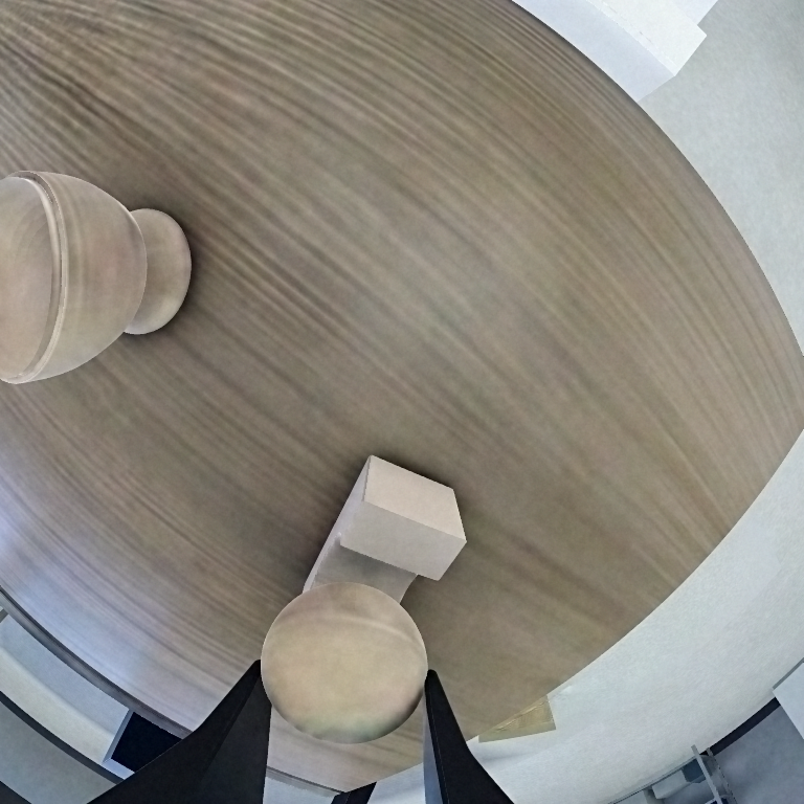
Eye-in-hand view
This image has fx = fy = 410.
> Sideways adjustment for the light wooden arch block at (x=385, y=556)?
right by 0.9 cm
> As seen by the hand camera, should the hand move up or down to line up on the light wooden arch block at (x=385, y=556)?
up
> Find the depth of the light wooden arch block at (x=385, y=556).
roughly 10.2 cm
